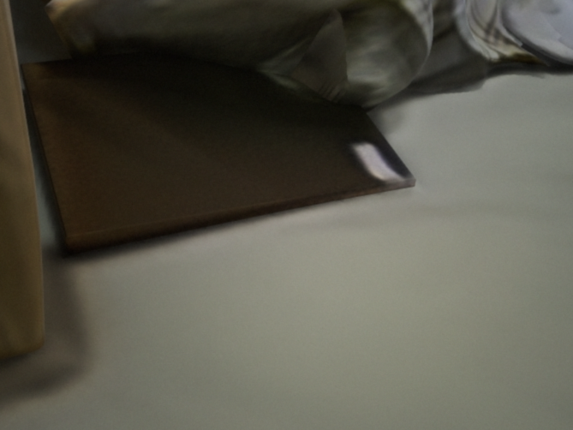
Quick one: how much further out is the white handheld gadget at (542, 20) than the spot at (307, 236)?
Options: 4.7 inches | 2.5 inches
4.7 inches
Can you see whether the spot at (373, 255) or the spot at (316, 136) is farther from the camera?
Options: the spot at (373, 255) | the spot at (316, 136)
the spot at (316, 136)
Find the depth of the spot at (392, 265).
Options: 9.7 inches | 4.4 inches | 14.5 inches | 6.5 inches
14.5 inches
